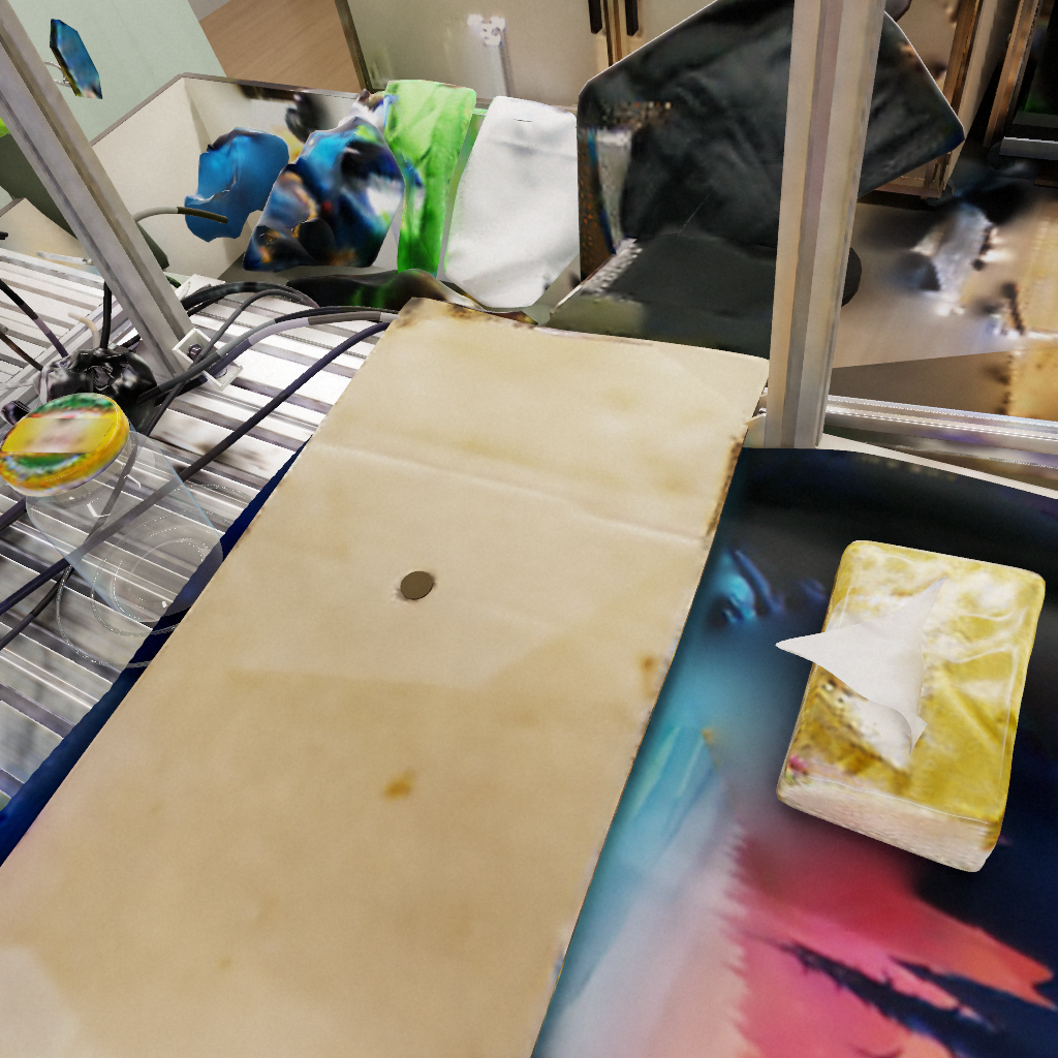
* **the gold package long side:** 0.14 m
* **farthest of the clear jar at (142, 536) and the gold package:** The clear jar
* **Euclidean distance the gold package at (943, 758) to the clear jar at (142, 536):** 0.43 m
